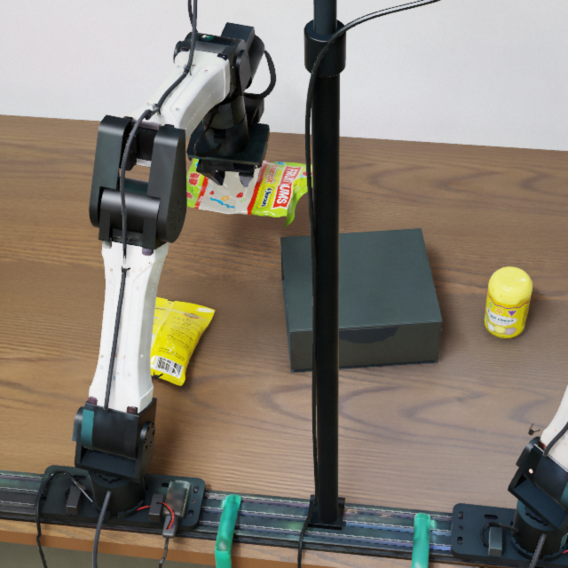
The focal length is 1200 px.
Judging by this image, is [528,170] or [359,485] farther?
[528,170]

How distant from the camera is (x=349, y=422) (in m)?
1.569

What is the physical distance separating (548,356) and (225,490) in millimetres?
483

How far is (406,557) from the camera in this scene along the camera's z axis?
1416 mm

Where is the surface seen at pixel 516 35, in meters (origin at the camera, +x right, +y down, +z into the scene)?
(0.365, -0.391, 1.890)

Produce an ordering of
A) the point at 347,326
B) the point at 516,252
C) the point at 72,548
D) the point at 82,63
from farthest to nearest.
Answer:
the point at 82,63, the point at 516,252, the point at 347,326, the point at 72,548

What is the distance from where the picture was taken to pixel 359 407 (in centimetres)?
158.5

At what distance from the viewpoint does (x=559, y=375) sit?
1616mm

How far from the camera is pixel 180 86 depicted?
4.442ft

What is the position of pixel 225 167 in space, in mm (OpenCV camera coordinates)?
(-77, -155, 1597)

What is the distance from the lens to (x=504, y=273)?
1.620 metres

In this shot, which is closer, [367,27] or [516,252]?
[516,252]

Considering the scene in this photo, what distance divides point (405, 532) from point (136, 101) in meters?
0.987

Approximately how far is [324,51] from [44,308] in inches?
35.99

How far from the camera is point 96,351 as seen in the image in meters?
1.666

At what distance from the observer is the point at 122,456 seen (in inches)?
55.30

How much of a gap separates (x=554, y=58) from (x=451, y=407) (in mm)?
651

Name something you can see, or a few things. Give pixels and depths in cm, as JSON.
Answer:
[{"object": "thin cable", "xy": [309, 177], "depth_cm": 102.0}, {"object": "yellow cylindrical candy bottle", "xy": [513, 299], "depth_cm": 160.2}]
